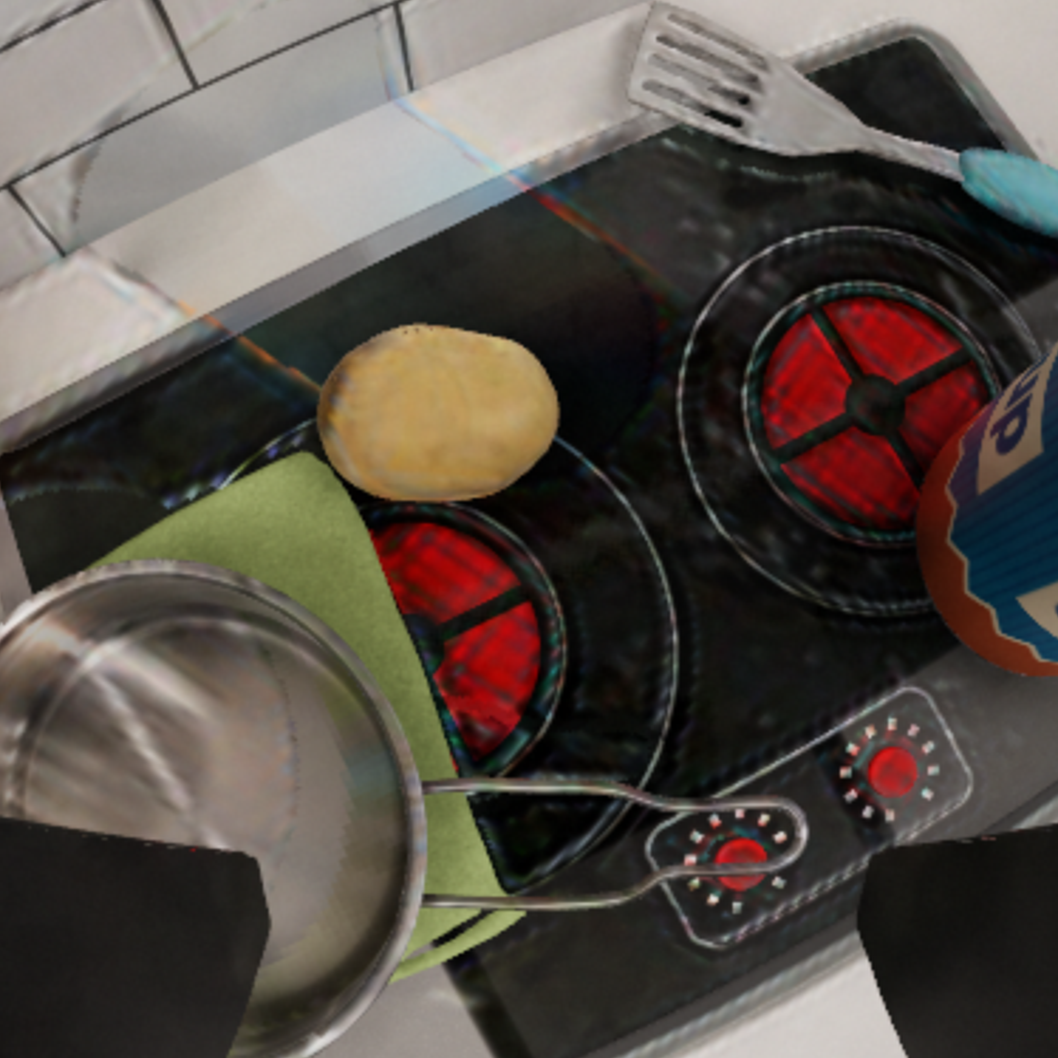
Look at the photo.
Please check if the yellow potato at [490, 417]'s width goes beyond 2 centimeters. True or false?
true

Please tell me the depth of the silver metal pot at [173, 734] as seen from the camera.
19.3 centimeters

